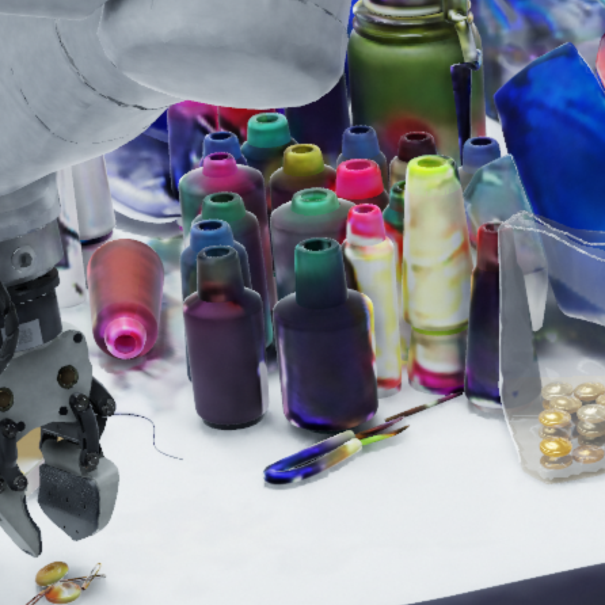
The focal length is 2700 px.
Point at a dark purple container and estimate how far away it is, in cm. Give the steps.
Position in the image: (327, 364)
Edge pixels: (319, 237), (329, 433)
Apparent span = sqrt((329 - 319)**2 + (433 - 237)**2) = 196 px
Real span ~ 11.8 cm
Distance from the camera = focal length * real span / apparent span = 2700 * 11.8 / 196 = 162.6 cm
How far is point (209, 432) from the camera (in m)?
1.648
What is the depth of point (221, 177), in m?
1.746
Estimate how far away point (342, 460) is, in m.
1.605
